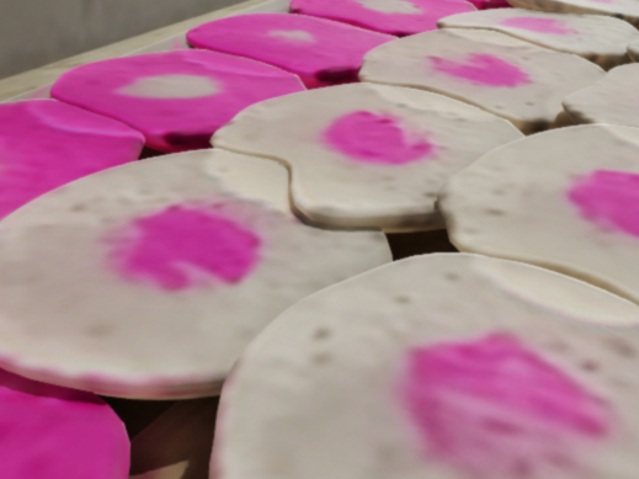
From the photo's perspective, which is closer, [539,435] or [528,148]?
[539,435]

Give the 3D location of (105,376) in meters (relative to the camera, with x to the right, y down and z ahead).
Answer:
(-0.031, 0.020, 0.112)

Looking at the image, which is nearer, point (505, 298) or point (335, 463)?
point (335, 463)

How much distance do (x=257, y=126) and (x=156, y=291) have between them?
75 millimetres

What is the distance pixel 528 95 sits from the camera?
0.217 meters

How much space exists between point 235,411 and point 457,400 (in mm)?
31

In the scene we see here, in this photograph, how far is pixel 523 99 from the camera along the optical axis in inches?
8.44

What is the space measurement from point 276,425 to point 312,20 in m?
0.239

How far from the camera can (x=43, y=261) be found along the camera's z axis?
0.466 ft

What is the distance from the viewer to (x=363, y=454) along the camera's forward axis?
0.307 ft

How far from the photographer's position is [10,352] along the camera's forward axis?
0.382 feet

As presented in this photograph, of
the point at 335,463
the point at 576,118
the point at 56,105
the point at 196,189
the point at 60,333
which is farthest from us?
the point at 56,105

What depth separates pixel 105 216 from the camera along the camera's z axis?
158 mm

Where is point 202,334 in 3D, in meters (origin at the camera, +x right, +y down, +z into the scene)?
(-0.019, 0.015, 0.122)

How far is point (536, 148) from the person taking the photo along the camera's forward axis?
0.566 ft

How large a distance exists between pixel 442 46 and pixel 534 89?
0.045m

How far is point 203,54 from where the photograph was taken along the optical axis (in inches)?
10.52
